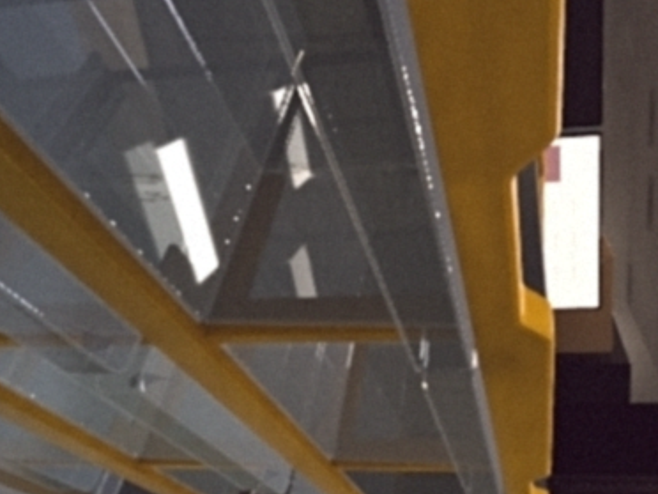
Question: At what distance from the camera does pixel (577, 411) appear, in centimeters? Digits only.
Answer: 132.4

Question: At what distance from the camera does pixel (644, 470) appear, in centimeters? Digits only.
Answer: 124.9

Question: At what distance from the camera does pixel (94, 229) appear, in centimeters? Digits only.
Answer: 13.5

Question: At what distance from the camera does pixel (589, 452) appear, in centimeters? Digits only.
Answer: 129.7

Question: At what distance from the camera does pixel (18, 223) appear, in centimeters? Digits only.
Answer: 13.4

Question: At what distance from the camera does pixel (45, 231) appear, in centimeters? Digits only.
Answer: 13.5

